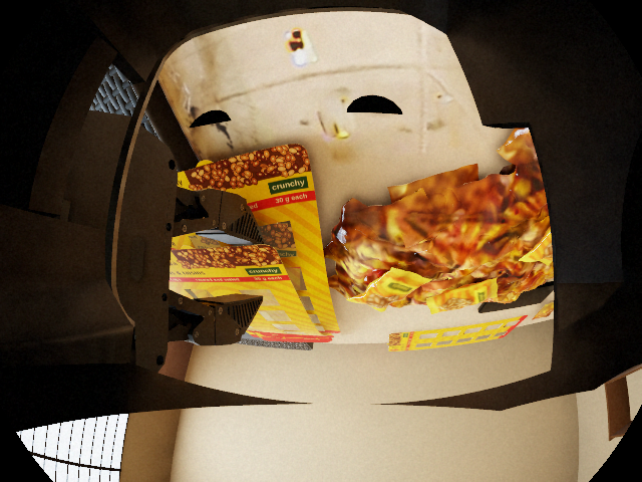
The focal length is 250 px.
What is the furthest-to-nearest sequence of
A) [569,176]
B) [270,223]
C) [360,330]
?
[360,330] > [270,223] > [569,176]

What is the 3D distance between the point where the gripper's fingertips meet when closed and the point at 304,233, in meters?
0.06

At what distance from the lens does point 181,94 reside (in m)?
0.15

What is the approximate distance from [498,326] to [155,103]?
70.4 centimetres

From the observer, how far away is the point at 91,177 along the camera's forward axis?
42 millimetres

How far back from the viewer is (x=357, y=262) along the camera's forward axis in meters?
0.23

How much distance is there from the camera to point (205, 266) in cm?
21.3

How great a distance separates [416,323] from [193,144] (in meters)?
0.46

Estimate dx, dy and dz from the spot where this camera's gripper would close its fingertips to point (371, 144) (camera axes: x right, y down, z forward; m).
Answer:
(0.100, -0.099, -0.034)

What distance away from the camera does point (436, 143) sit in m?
0.17

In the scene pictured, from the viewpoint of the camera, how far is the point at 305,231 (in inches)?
8.96

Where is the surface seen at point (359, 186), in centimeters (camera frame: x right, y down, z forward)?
(3.3, -4.7, 20.7)

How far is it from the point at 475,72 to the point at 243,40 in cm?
16.3

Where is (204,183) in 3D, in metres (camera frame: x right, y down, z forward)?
(-0.098, -0.049, 0.189)

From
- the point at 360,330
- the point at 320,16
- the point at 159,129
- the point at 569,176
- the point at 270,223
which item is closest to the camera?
the point at 569,176

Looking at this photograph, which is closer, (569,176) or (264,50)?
(569,176)

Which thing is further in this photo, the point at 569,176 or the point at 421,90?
the point at 421,90

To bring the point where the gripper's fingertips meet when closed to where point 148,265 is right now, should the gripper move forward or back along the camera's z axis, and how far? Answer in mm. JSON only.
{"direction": "back", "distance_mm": 143}

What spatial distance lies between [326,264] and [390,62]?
0.758 ft

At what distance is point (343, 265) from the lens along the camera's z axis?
0.855ft

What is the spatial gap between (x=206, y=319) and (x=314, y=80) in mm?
161

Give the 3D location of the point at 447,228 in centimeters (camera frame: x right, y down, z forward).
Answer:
(11.0, -1.1, 19.6)

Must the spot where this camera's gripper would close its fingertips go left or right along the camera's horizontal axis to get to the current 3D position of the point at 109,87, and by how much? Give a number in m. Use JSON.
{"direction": "left", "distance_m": 0.106}

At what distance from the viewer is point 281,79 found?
141 mm

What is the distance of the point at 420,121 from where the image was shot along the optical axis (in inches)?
6.07

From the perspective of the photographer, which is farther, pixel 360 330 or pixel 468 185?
pixel 360 330

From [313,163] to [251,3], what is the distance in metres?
0.17
